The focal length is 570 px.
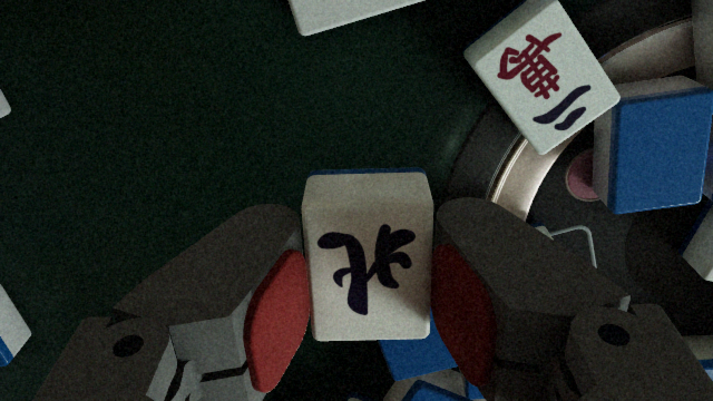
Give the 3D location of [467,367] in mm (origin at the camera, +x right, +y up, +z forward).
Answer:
(28, -42, 143)

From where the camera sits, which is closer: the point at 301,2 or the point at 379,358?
the point at 301,2

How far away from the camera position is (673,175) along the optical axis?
0.213 metres

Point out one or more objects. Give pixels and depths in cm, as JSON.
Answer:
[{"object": "tile", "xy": [365, 273], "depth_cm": 15.4}]

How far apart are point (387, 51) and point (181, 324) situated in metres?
0.134

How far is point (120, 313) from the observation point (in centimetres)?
12.5

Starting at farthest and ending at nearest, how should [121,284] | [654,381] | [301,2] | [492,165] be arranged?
[121,284]
[492,165]
[301,2]
[654,381]

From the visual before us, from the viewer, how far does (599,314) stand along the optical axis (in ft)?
0.383

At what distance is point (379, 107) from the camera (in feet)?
0.736

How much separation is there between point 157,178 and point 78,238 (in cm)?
4.9

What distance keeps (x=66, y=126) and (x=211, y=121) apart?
58 millimetres

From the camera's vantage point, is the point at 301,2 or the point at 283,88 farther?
the point at 283,88

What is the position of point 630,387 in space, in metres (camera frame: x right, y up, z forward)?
(0.049, -0.033, 0.101)

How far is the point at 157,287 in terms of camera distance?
5.15 inches

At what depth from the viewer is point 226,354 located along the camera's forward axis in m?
0.128

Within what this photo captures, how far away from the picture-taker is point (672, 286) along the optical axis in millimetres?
262

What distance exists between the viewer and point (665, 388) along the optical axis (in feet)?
0.330

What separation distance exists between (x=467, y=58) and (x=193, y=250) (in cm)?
11.9
